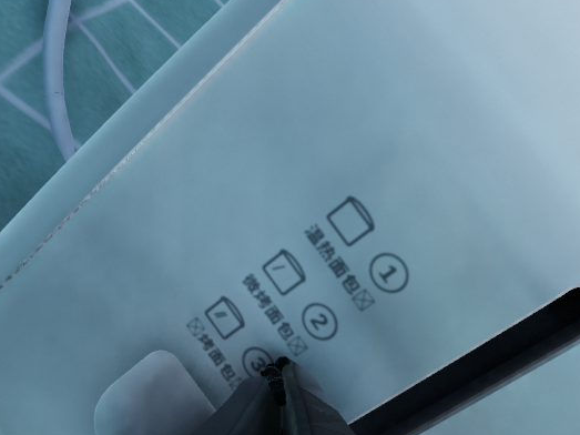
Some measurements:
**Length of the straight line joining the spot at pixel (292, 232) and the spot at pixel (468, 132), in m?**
0.028 m

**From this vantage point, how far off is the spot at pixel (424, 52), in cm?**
10.0 cm

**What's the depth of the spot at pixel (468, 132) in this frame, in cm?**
9.9 cm

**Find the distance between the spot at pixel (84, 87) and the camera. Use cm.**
26.5 cm

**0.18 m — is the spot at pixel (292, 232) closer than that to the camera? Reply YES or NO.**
YES

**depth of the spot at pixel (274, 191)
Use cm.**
11.4 cm

